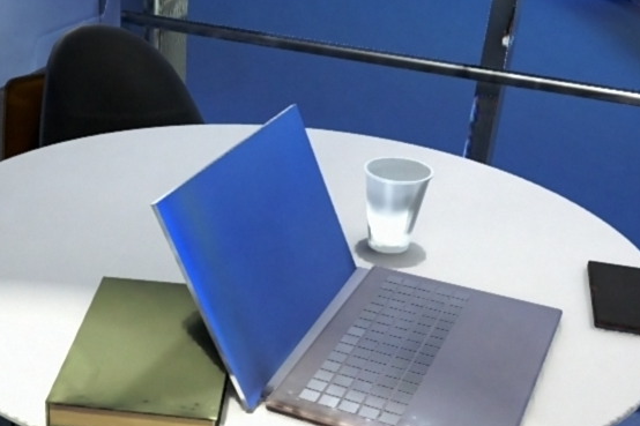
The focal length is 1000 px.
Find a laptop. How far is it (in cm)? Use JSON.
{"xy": [463, 371], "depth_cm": 93.0}
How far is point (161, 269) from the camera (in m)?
1.12
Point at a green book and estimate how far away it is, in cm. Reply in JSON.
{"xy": [149, 387], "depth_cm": 86.4}
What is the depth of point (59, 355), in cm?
96.3
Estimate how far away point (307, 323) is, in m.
0.99
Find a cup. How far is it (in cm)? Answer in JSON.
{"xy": [403, 193], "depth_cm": 112.3}
